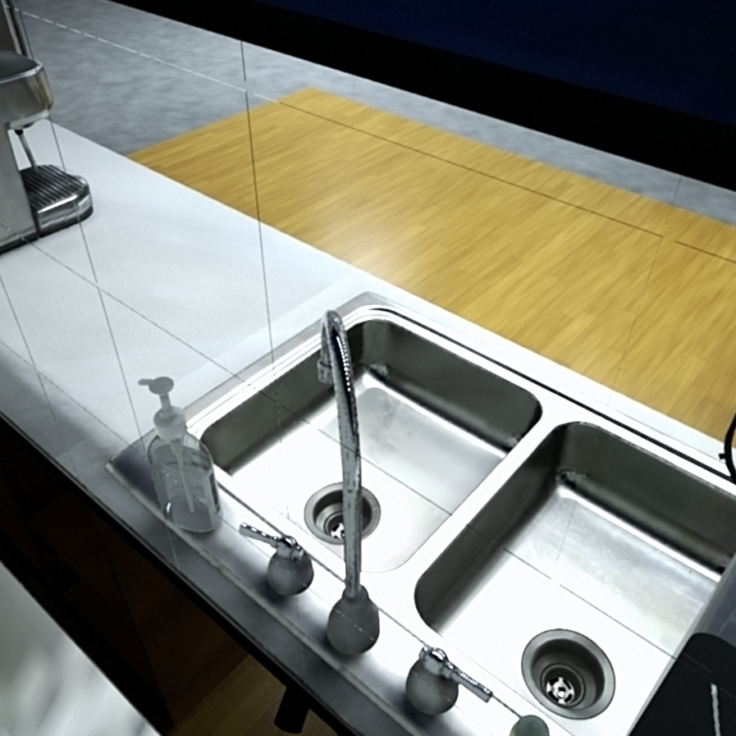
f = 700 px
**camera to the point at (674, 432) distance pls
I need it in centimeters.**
100.4cm

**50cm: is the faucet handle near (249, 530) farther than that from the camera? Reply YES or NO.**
YES

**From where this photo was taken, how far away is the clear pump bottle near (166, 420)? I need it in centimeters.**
75.8cm

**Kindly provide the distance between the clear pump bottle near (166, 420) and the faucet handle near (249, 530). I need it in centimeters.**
15.5cm

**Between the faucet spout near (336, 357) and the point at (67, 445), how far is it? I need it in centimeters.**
54.4cm

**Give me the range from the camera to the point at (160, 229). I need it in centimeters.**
142.1cm

